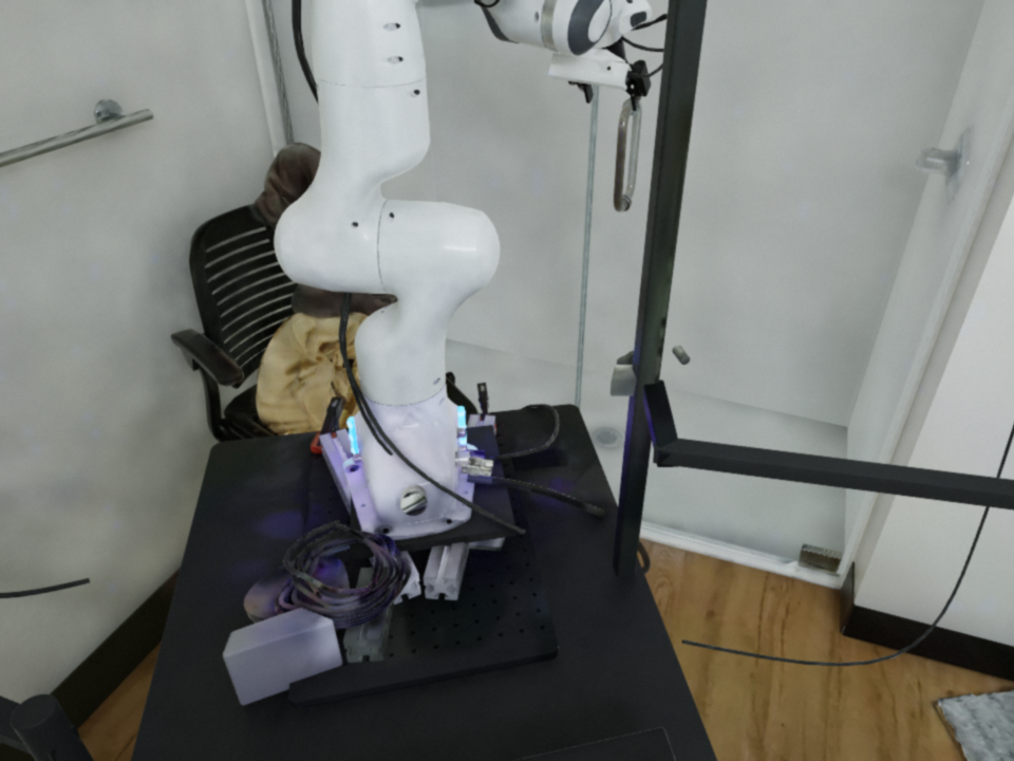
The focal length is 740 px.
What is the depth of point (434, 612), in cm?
91.5
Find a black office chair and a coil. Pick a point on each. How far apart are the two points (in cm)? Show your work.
Black office chair: pixel (218, 354), depth ≈ 139.7 cm
Coil: pixel (349, 538), depth ≈ 90.3 cm
Gap in the image plane ≈ 48.4 cm
Depth gap = 139.7 − 90.3 = 49.4 cm
Straight-line distance = √(gap in the image plane² + depth gap²) = √(48.4² + 49.4²) = 69.2 cm
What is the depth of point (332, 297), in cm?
167.8
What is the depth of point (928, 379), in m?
1.523
